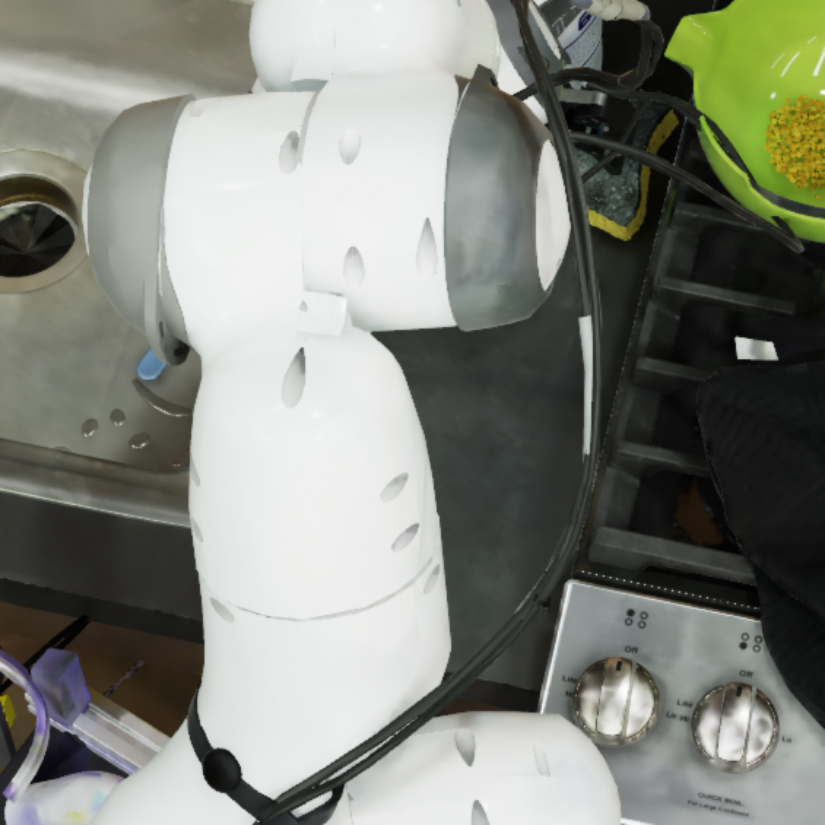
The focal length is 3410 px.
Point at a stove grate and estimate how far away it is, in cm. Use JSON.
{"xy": [660, 373], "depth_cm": 207.4}
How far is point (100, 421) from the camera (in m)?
2.314
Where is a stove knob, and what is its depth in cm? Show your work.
Location: (742, 733)
Edge pixels: (735, 681), (735, 773)
Size in pixels = 773 - 681 = 92 px
True size ≈ 5.4 cm
Distance from the camera = focal length * true size / size in pixels = 3410 * 5.4 / 92 = 200.2 cm
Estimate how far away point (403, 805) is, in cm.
158.9
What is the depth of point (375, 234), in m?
1.474
